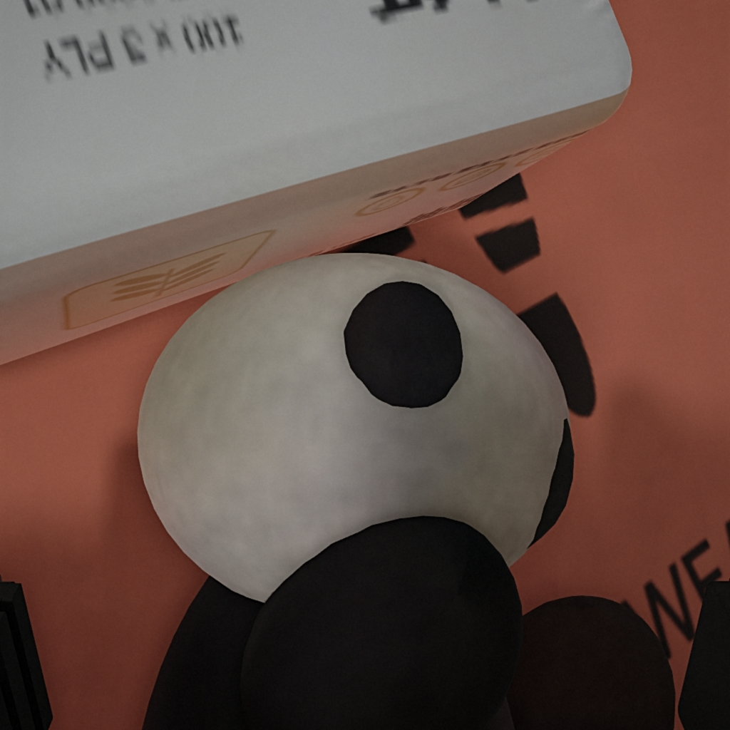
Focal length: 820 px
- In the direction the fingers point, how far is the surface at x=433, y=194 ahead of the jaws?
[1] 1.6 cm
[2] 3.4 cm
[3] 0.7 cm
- [2] 3.4 cm
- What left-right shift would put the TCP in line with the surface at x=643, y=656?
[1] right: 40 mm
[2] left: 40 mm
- [1] right: 40 mm
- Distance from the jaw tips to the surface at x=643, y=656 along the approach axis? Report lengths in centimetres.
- 0.8 cm.
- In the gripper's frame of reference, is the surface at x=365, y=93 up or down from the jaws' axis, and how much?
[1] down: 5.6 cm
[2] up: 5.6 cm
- [2] up: 5.6 cm
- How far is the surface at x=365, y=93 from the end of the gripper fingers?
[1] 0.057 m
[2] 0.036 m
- [1] 0.057 m
